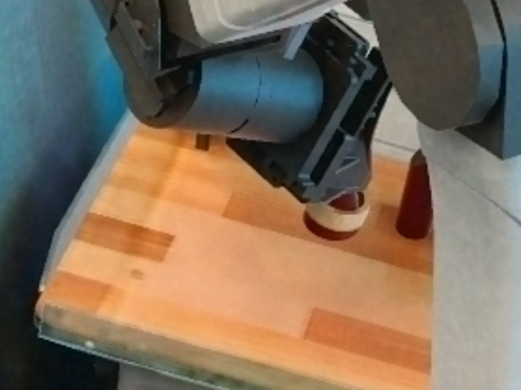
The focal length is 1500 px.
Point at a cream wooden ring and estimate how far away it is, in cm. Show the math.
Position in the image: (329, 221)
Edge pixels: (315, 220), (369, 208)
Apparent span = √((369 - 315)² + (220 - 208)²) = 55 px
Physical span ≈ 3.6 cm
Depth = focal length · physical span / apparent span = 1500 · 3.6 / 55 = 98.2 cm
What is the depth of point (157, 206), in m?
1.068
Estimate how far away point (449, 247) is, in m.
0.579
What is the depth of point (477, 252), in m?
0.562
